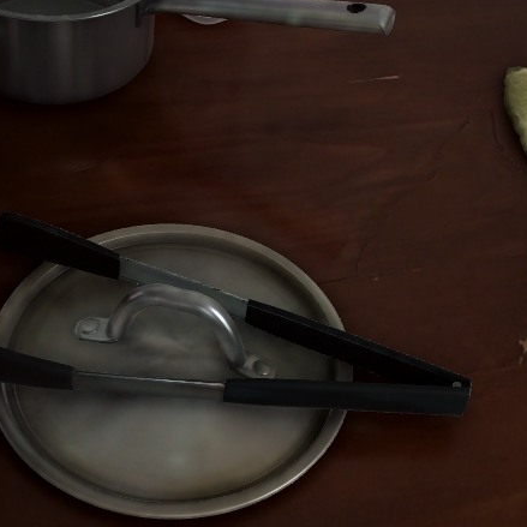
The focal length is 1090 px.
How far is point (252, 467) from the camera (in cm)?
54.3
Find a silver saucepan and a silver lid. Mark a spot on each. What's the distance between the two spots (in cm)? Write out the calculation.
Silver saucepan: pixel (31, 17), depth ≈ 65.1 cm
Silver lid: pixel (147, 479), depth ≈ 53.0 cm
Gap across the image ≈ 26.5 cm
Depth gap = 65.1 - 53.0 = 12.1 cm
Total distance = sqrt(gap across the image^2 + depth gap^2) = sqrt(26.5^2 + 12.1^2) = 29.1 cm
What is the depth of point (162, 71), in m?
0.758
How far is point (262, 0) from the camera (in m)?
0.672
